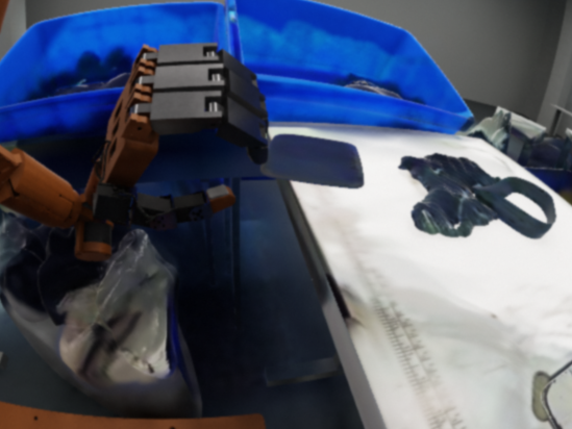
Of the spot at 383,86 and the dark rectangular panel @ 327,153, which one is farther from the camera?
The spot at 383,86
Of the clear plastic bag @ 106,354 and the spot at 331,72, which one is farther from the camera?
The spot at 331,72
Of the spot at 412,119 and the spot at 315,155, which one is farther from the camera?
The spot at 412,119
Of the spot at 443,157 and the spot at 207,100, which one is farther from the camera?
The spot at 443,157
